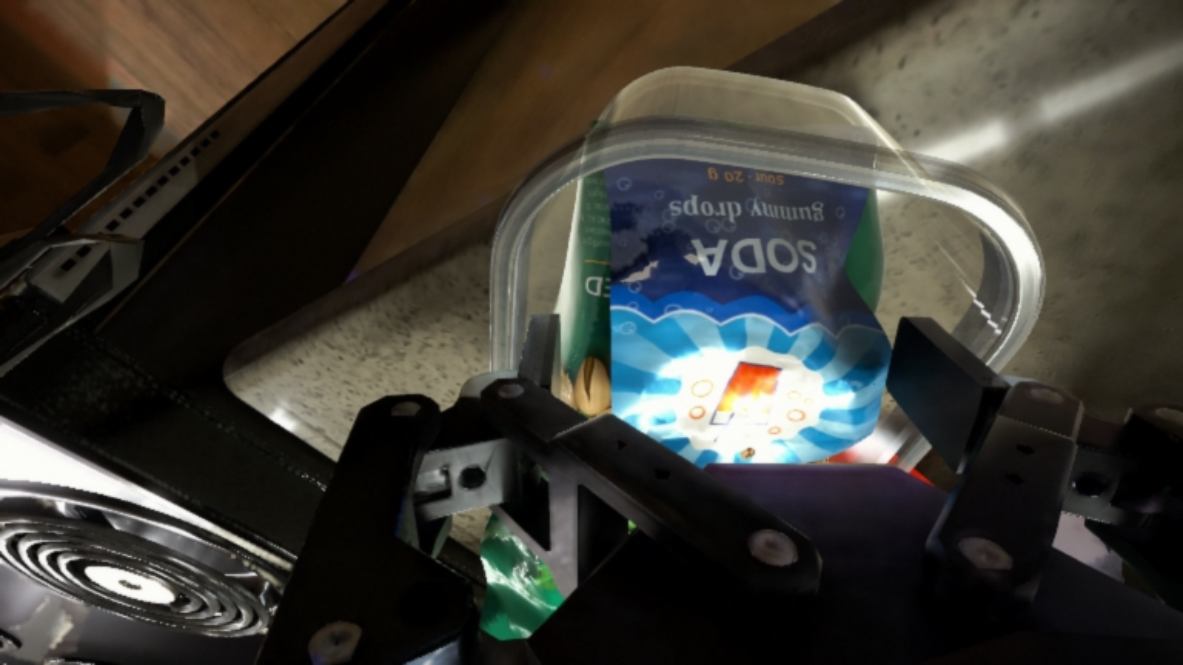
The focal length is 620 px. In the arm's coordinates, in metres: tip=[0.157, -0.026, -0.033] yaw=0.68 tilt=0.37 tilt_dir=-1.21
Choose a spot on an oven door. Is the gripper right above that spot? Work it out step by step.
Oven door: at (217, 150)
Where the gripper would land: (715, 306)
Offset right in the picture ~ -0.306 m
Offset up in the picture ~ -0.081 m (measured in the arm's xy plane; from this camera angle, the point appears above the landing spot)
Picture right, in the arm's axes = (cos(yaw), sin(yaw)) = (cos(0.68), sin(0.68)) = (0.778, 0.629)
Picture up, in the arm's axes = (-sin(yaw), cos(yaw)) = (-0.629, 0.778)
Move = offset right * picture right + offset up * picture up = -0.306 * (0.778, 0.629) + (-0.081) * (-0.629, 0.778) = (-0.187, -0.255) m
New position = tip + move = (0.157, -0.026) + (-0.187, -0.255) = (-0.030, -0.281) m
Distance to move = sqrt((-0.187)**2 + (-0.255)**2) = 0.316 m
Lined up (within 0.02 m)? 0.316 >= 0.02, so no
